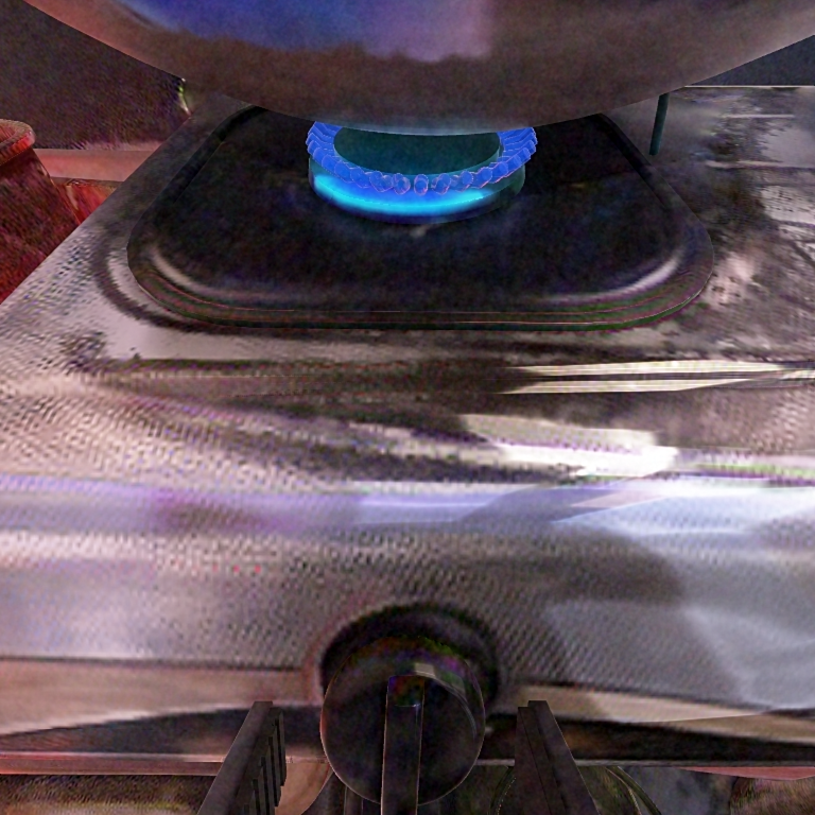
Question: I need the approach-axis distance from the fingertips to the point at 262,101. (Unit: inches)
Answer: around 0.9in

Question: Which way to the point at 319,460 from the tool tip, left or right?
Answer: left

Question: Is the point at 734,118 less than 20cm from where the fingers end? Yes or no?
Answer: no

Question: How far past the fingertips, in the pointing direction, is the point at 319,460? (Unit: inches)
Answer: around 0.4in

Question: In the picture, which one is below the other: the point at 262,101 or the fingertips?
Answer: the fingertips

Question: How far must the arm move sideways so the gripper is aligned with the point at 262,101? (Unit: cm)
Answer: left by 3.5cm

